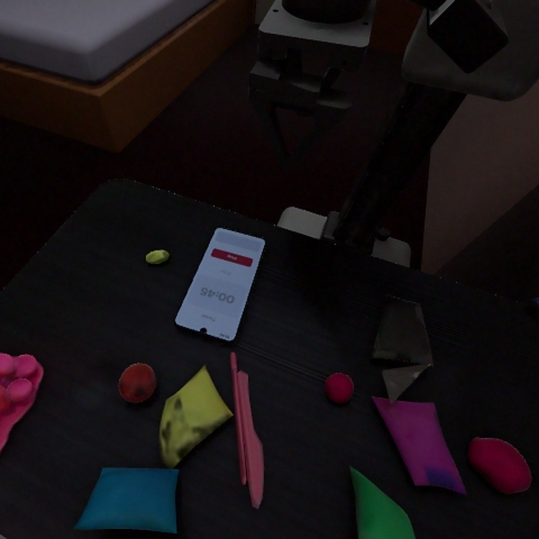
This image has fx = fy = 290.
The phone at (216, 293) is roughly 0.070 m across.
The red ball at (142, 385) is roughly 0.031 m across.
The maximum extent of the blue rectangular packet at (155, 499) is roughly 0.060 m.
